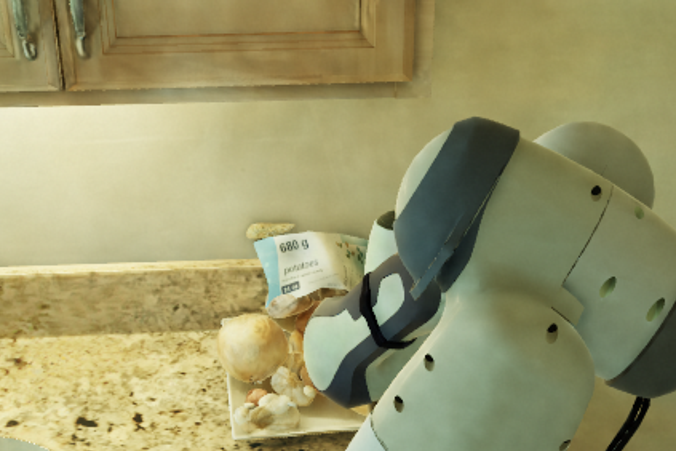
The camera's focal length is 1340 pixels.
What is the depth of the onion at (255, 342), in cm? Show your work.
True size ≈ 9.0 cm
Opposite edges: (227, 371), (276, 322)
Apparent size = √((276 - 227)² + (371 - 322)²) = 69 px
Depth = focal length × true size / apparent size = 1340 × 9.0 / 69 = 174.8 cm
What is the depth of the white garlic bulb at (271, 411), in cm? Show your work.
True size ≈ 8.5 cm
Opposite edges: (233, 415), (298, 409)
Apparent size = √((298 - 233)² + (415 - 409)²) = 65 px
Depth = focal length × true size / apparent size = 1340 × 8.5 / 65 = 175.2 cm
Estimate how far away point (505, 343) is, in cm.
73.2
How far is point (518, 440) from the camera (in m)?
0.74
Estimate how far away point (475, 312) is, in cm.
75.1
